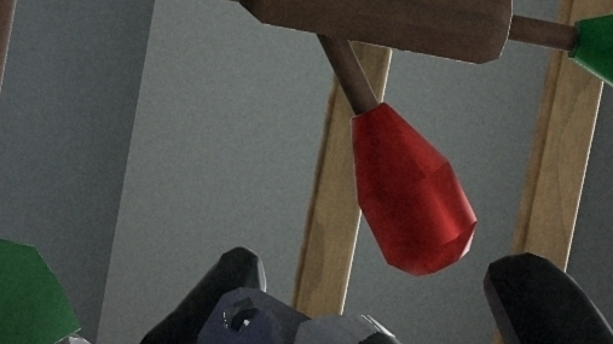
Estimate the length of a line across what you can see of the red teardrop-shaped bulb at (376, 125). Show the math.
Physical span ≈ 3.8 cm
Edges: (334, 37), (444, 267)
Apparent span = sqrt((444 - 334)^2 + (267 - 37)^2) = 255 px
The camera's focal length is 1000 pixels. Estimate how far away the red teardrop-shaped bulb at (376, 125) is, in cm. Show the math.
Distance = focal length * physical span / apparent span = 1000 * 3.8 / 255 = 14.9 cm
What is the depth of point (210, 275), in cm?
14.6
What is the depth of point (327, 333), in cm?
7.0
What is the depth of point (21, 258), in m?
0.17
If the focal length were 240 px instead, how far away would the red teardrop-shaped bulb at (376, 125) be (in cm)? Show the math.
Distance = focal length * physical span / apparent span = 240 * 3.8 / 255 = 3.6 cm
